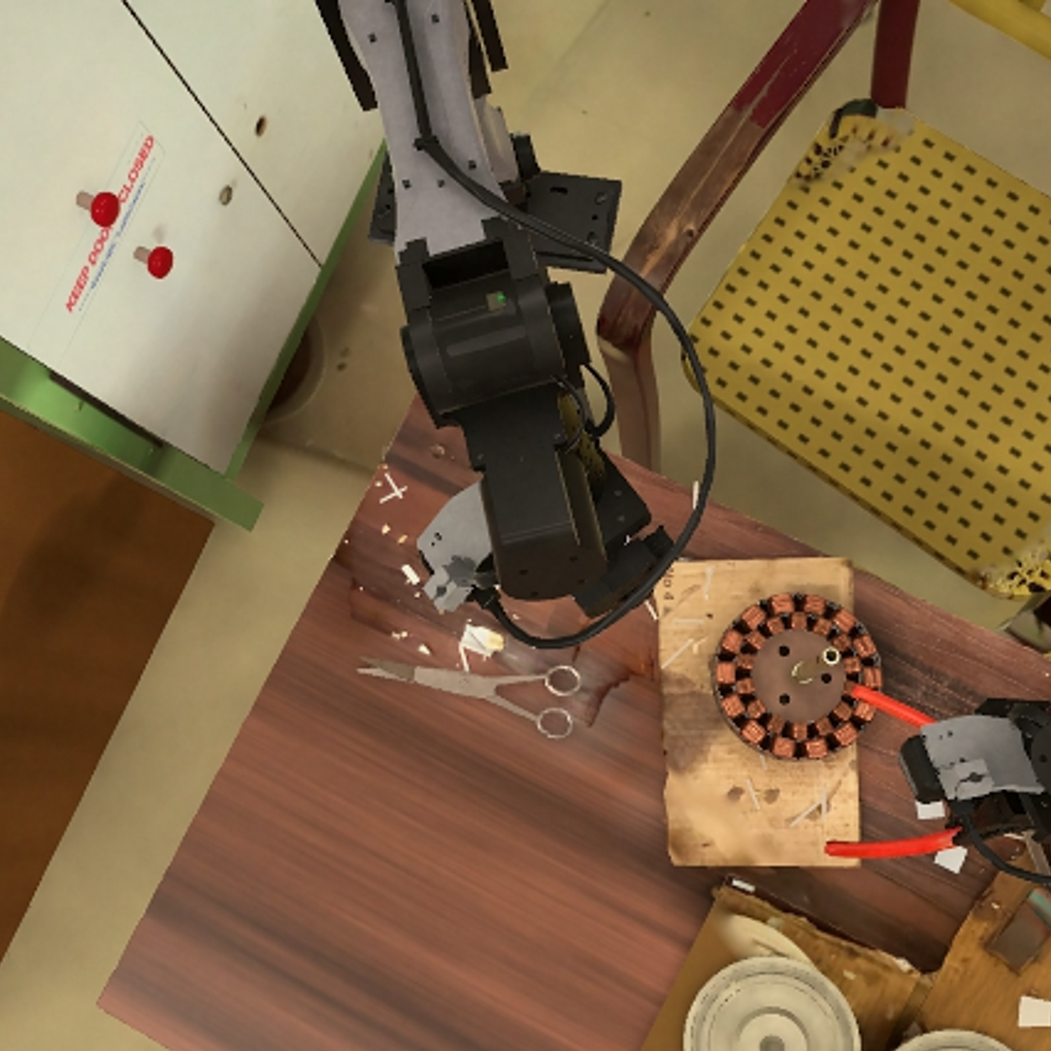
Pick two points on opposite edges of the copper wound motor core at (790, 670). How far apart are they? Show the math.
Actual size ≈ 13.2 cm
Edge pixels: (736, 616), (856, 737)
Size in pixels = √((856 - 736)² + (737 - 616)²) = 170 px
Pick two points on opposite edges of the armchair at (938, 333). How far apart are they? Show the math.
Actual size ≈ 37.3 cm
Edge pixels: (821, 478), (1049, 197)
Size in pixels = √((1049 - 821)² + (478 - 197)²) = 362 px
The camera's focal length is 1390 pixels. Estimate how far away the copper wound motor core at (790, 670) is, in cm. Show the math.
Distance = focal length · actual size / size in pixels = 1390 · 13.2 / 170 = 107.9 cm
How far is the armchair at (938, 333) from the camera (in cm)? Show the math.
Distance = focal length · actual size / size in pixels = 1390 · 37.3 / 362 = 143.2 cm
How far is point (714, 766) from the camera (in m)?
1.120
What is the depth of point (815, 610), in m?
1.097
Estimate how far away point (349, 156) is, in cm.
176.4
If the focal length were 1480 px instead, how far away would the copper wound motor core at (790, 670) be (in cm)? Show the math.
Distance = focal length · actual size / size in pixels = 1480 · 13.2 / 170 = 114.9 cm
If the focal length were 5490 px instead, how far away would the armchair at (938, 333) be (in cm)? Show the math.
Distance = focal length · actual size / size in pixels = 5490 · 37.3 / 362 = 565.7 cm
